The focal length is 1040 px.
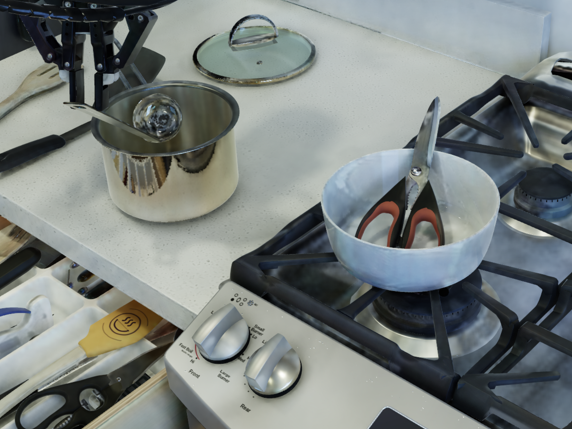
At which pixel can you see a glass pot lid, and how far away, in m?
(289, 56), 1.504 m

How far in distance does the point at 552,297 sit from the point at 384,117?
1.421 feet

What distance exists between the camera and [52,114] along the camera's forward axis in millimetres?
1435

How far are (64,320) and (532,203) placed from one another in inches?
22.47

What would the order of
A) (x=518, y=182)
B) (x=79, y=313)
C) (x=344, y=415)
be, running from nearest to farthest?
(x=344, y=415)
(x=518, y=182)
(x=79, y=313)

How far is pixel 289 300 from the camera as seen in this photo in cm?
103.3

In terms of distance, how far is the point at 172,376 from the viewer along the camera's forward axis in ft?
3.383

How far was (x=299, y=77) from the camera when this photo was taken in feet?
4.876

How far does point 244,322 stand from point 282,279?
100 mm

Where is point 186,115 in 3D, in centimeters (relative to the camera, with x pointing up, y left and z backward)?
(12.2, 12.3, -129.3)

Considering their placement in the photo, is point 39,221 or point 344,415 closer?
point 344,415

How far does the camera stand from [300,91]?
145.4cm

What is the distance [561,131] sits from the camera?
133.3cm

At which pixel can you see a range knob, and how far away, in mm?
[263, 369], 951 mm

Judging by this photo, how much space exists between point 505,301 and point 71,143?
604mm

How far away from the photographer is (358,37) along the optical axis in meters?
1.583

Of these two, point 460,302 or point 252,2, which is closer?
point 460,302

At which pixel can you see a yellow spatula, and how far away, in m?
[131, 330], 1.218 m

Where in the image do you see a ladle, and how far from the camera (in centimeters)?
(158, 113), 125.7 centimeters

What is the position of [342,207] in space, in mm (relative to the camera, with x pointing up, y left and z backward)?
(7, -60, -1099)

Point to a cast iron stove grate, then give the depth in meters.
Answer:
(472,393), 0.913 meters

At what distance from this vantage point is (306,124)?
1380 millimetres
